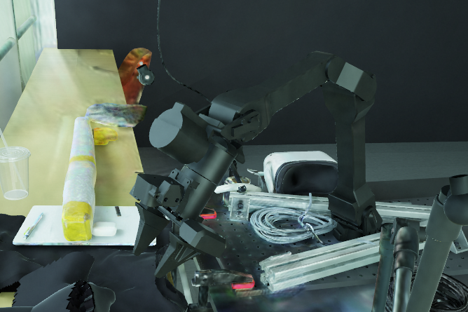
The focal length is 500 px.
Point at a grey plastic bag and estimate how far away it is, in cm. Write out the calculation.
Pixel: (106, 110)
Edge pixels: (86, 113), (144, 116)
Size in pixels = √((144 - 86)² + (116 - 113)²) = 58 px
True size ≈ 22.8 cm
Distance from the camera = focal length · true size / size in pixels = 500 · 22.8 / 58 = 196.6 cm
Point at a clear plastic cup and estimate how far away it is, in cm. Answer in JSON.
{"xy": [8, 178], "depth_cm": 124.9}
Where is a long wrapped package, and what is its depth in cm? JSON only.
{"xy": [80, 195], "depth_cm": 112.6}
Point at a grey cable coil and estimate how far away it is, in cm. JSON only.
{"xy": [298, 238], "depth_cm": 101.5}
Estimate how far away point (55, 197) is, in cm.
131.0
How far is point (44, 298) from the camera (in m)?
0.818
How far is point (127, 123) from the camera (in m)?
1.876
